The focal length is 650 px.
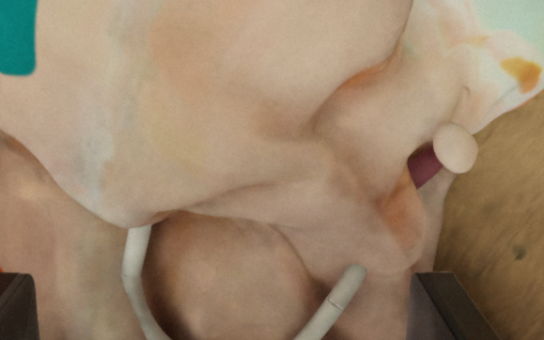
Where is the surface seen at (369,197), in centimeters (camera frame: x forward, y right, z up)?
(15.9, 2.4, -0.7)

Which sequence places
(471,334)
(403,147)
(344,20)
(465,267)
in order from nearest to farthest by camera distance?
(471,334), (344,20), (403,147), (465,267)

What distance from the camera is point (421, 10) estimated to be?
16.8 centimetres

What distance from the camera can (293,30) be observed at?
126mm

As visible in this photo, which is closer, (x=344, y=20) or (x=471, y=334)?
(x=471, y=334)

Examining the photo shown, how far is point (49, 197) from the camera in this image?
0.164 metres

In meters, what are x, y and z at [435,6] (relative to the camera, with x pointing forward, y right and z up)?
(0.167, 0.041, 0.042)

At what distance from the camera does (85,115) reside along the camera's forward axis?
12.8 centimetres

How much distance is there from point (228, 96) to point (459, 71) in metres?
0.065

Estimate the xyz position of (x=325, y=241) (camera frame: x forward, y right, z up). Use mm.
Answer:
(170, 14, -19)

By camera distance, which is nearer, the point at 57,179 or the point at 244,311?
the point at 57,179

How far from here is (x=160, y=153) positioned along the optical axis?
0.412 feet

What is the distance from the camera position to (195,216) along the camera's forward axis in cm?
17.7

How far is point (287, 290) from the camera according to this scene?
179 millimetres

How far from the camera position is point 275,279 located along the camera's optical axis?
7.01 inches

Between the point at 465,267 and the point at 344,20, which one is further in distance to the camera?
the point at 465,267

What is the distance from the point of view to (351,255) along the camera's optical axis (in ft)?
0.573

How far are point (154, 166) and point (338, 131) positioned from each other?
0.147ft

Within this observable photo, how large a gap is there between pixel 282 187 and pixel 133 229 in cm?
4.3

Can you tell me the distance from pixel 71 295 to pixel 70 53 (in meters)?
0.069

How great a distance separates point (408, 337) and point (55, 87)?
86 millimetres

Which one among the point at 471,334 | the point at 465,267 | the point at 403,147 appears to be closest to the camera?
the point at 471,334
